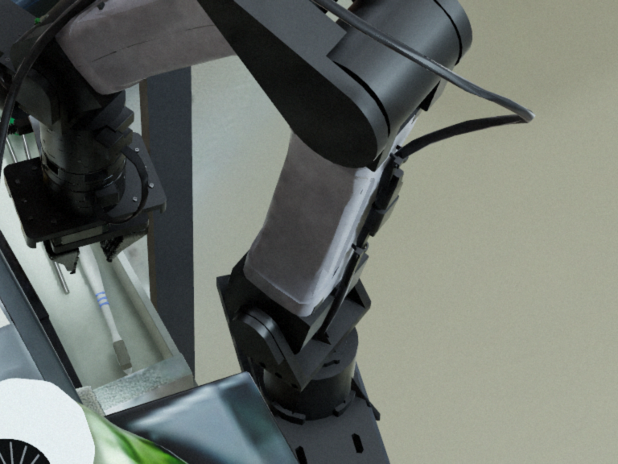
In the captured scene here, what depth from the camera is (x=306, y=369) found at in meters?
1.151

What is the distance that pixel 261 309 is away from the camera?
112.4 cm

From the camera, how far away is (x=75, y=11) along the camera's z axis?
1.030 m

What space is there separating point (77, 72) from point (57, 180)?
0.479 ft

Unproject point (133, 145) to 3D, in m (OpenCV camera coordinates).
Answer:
(-0.125, -0.062, 1.249)

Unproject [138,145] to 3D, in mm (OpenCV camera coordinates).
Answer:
(-122, -62, 1249)

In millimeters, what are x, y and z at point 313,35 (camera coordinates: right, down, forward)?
(2, -98, 879)

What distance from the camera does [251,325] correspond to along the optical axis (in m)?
1.113

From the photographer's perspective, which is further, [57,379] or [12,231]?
[12,231]

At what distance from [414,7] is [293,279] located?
0.769 feet

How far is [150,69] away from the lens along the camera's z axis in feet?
3.339

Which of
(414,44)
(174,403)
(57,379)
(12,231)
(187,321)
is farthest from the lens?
(187,321)

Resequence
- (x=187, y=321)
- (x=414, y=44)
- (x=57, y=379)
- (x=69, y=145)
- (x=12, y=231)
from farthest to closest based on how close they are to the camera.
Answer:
1. (x=187, y=321)
2. (x=12, y=231)
3. (x=69, y=145)
4. (x=57, y=379)
5. (x=414, y=44)

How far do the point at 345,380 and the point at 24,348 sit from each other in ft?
0.857

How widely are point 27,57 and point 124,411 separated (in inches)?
11.52

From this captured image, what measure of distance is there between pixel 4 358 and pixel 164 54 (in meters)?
0.197

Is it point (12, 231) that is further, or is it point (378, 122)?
point (12, 231)

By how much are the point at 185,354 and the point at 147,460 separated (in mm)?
1254

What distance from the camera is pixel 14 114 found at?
1.167 meters

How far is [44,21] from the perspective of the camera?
1074mm

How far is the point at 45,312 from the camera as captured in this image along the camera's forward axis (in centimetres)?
136.9

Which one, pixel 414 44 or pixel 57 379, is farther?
pixel 57 379

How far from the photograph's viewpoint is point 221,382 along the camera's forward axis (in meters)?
0.838
